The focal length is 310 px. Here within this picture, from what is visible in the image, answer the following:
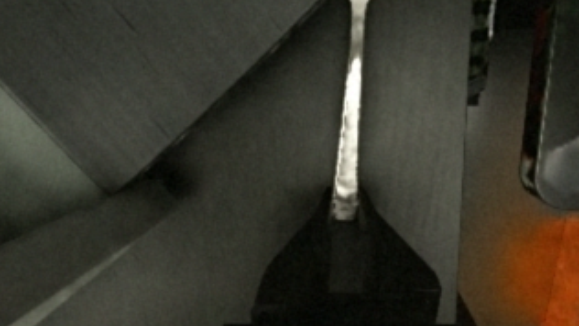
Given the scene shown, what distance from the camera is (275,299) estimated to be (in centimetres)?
10.5

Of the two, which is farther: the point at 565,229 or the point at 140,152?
the point at 565,229

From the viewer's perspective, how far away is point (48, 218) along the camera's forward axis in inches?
6.58

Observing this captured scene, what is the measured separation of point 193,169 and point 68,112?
0.065 metres

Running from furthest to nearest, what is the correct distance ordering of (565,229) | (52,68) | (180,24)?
1. (565,229)
2. (52,68)
3. (180,24)

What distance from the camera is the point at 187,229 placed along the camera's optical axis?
0.675 ft

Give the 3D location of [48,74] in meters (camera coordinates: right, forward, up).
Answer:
(-0.095, 0.146, 0.036)

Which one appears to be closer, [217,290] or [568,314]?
[217,290]

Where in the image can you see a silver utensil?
[347,152]

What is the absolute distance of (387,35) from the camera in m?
0.156

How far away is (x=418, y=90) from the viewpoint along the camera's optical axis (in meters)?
0.158

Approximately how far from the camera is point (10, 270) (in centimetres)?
10.4

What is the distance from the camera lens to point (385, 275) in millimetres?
108

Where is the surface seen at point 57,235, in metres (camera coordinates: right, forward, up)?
(-0.075, 0.118, -0.025)

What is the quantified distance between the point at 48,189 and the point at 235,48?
0.114 meters

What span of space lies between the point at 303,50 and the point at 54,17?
0.102 meters

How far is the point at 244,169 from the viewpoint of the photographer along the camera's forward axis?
0.189m
